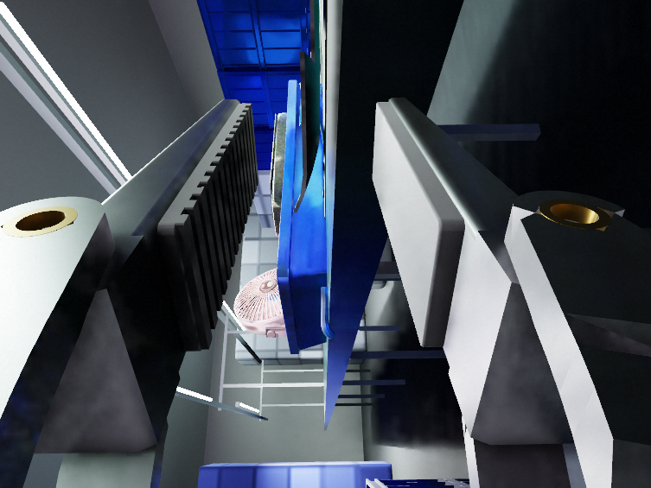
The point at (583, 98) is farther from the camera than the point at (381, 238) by 100.0 cm.
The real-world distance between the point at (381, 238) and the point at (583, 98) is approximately 129.3 cm.
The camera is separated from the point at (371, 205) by 20.1 cm.
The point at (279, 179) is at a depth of 54.3 cm.
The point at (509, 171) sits 172.6 cm from the camera.
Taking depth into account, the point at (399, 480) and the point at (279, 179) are 162.3 cm apart.
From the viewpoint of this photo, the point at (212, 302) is 6.3 cm away.
